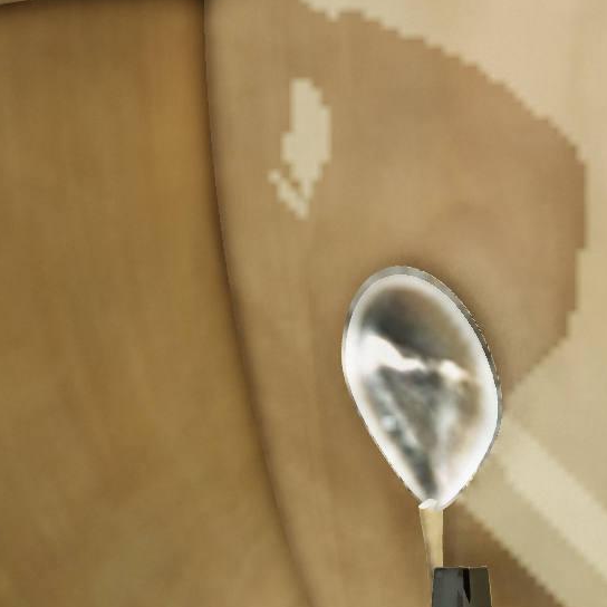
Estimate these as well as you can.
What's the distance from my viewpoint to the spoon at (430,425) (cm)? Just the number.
9.2
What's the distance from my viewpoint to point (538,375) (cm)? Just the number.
7.6
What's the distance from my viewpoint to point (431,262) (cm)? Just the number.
8.3
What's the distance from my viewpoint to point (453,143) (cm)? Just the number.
7.4
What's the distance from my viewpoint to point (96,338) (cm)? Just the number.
9.9
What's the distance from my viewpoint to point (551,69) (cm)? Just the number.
6.0
